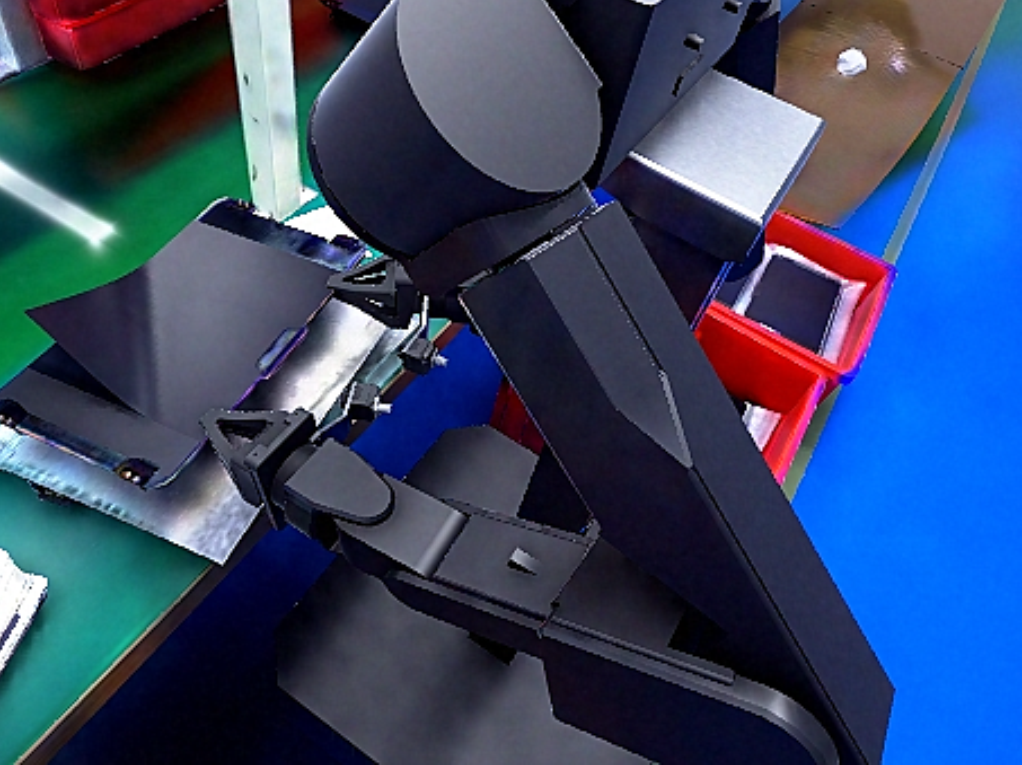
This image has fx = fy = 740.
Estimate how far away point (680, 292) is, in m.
0.549
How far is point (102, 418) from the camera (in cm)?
63.6
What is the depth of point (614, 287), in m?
0.356
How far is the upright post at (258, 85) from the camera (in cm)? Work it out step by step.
Actual size ≈ 6.5 cm
Edges: (237, 88), (295, 81)
Apparent size = √((295 - 237)² + (88 - 81)²) = 58 px
Distance from the camera = focal length · actual size / apparent size = 740 · 6.5 / 58 = 82.9 cm
